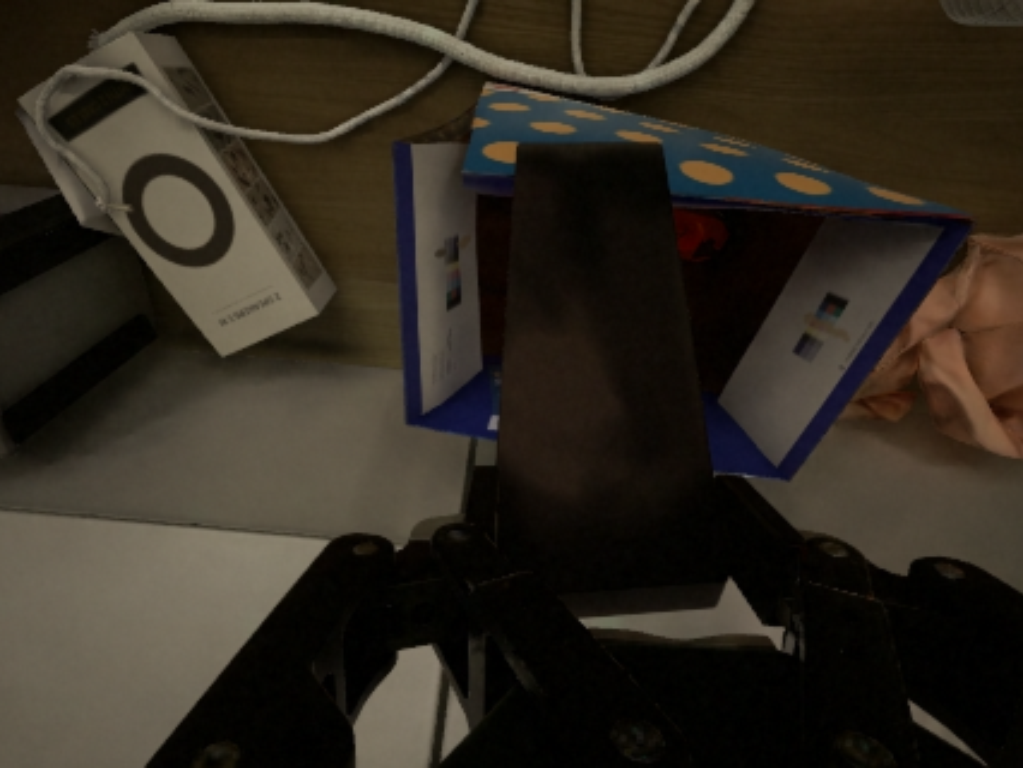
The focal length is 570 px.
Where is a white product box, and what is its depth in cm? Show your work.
Pixel: (174, 181)
Endpoints: (122, 235), (249, 154)
Size in the image = √((249 − 122)² + (235 − 154)²) = 151 px
True size ≈ 12.4 cm
Distance from the camera = focal length × true size ÷ size in the image = 570 × 12.4 ÷ 151 = 46.8 cm
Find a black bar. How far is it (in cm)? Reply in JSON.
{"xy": [632, 445], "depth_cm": 16.4}
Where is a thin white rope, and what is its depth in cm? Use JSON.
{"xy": [44, 102], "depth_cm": 41.3}
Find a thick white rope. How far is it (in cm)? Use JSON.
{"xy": [159, 13], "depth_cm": 42.1}
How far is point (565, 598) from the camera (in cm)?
15.3
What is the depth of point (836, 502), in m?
0.466
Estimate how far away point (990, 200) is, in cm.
46.8
